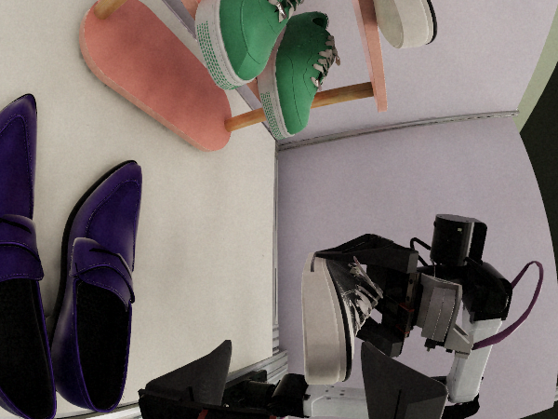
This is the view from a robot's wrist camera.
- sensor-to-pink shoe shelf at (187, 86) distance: 438 millimetres.
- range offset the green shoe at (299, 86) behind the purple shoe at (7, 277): 213 millimetres.
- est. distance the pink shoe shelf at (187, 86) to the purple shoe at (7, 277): 430 millimetres.
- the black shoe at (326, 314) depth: 178 millimetres.
